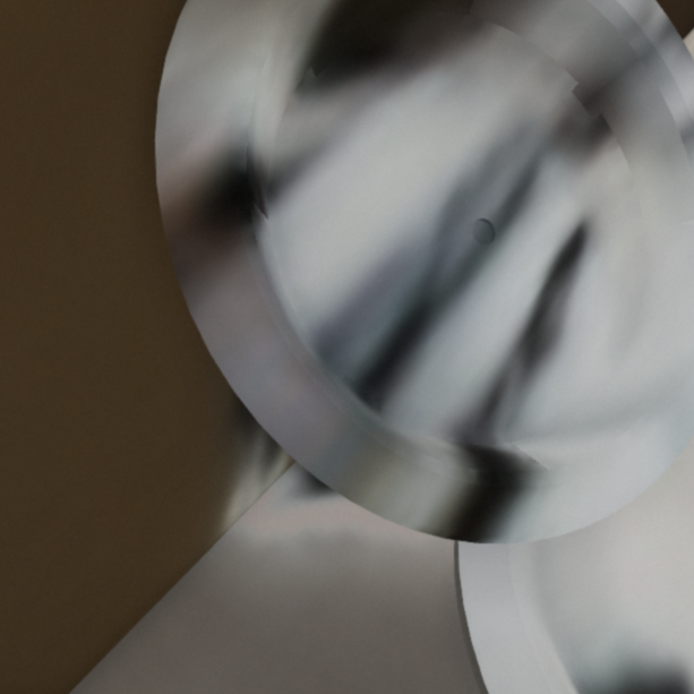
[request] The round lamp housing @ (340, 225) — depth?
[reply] approx. 11.8 centimeters
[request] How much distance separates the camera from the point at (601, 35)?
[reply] approx. 13.0 centimeters
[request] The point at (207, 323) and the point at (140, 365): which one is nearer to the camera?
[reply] the point at (207, 323)
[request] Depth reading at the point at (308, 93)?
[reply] approx. 11.9 centimeters
